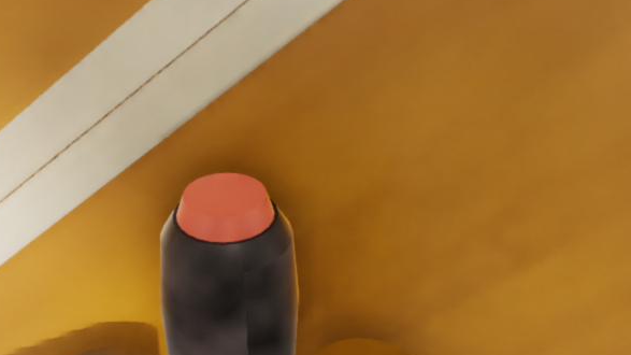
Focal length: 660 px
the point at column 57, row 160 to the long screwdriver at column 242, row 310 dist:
5.6 cm.
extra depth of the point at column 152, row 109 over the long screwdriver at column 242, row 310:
2.3 cm.
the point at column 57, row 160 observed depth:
13.3 cm.
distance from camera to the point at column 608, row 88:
13.7 cm.
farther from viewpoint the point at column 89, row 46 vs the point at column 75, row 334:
The point at column 75, row 334.
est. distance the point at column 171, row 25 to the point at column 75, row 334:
8.2 cm.
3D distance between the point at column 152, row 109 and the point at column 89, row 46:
1.7 cm.
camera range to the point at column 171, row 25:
12.2 cm.
